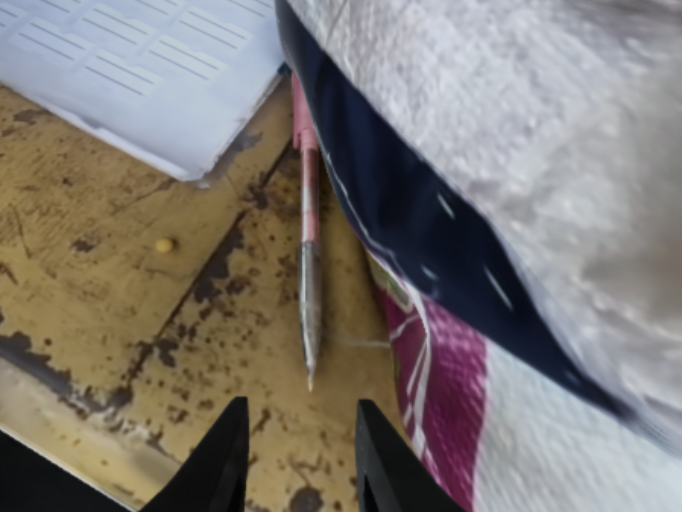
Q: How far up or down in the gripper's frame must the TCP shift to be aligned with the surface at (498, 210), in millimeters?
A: up 45 millimeters
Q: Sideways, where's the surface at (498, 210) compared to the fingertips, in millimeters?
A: right 41 millimeters
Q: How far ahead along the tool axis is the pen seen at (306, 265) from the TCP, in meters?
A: 0.064 meters
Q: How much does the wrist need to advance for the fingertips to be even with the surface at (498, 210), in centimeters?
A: 1.4 centimeters
